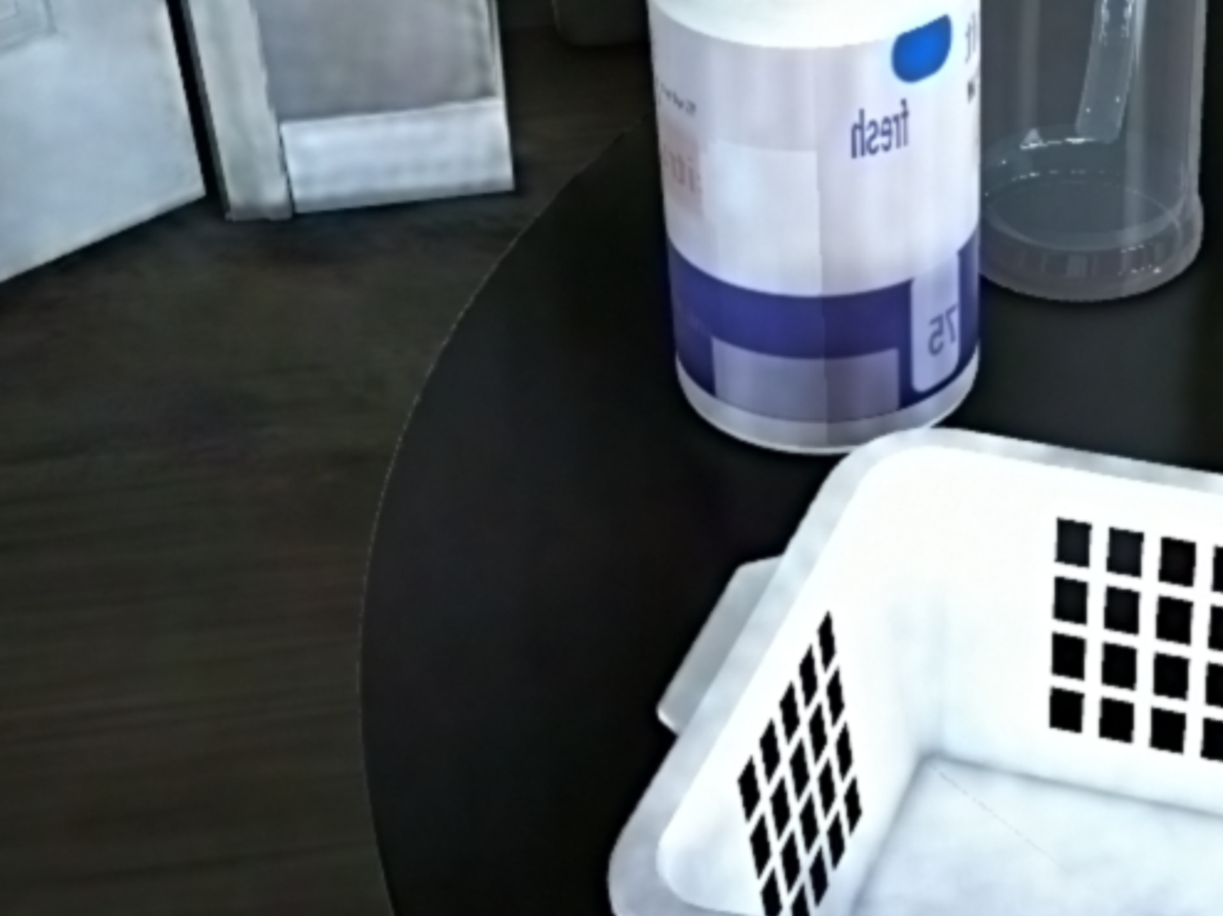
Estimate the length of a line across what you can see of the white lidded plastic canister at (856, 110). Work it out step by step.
True span ≈ 10.7 cm
Endpoints: (656, 118), (979, 106)
Apparent span = √((979 - 656)² + (118 - 106)²) = 323 px
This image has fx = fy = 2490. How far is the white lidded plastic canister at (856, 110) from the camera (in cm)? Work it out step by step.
Depth = focal length × true span / apparent span = 2490 × 10.7 / 323 = 82.5 cm
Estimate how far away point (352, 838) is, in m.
1.779
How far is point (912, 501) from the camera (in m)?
0.687
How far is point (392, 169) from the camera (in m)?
2.482
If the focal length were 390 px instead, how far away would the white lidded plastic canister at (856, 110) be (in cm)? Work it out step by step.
Depth = focal length × true span / apparent span = 390 × 10.7 / 323 = 12.9 cm
